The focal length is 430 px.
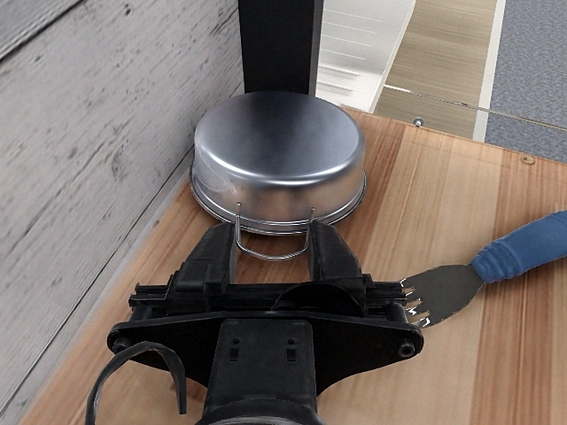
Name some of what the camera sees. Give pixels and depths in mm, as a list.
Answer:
- white cabinet (495, 25): 574 mm
- fork (546, 235): 211 mm
- silver metal pot (319, 173): 196 mm

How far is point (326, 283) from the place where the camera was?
141 mm

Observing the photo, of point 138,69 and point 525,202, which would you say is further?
point 525,202

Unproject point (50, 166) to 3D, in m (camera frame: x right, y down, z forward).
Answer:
(-0.083, -0.017, 0.153)

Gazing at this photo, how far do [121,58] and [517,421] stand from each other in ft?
0.719

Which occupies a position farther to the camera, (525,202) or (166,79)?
(525,202)

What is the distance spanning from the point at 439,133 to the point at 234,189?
153 mm

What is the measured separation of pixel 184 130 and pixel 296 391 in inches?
6.65

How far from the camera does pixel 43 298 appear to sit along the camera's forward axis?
0.554 feet

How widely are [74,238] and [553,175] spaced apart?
0.262m

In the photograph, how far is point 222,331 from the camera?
13.0cm

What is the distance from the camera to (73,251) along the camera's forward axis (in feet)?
0.588

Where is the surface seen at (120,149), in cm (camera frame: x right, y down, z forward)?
(-7.2, -2.8, 19.0)

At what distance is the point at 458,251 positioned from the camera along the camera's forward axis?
225 mm

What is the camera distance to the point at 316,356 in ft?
0.467

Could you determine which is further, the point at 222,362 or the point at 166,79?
the point at 166,79

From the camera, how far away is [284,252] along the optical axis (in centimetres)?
22.3

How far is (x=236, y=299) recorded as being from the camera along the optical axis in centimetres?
15.4
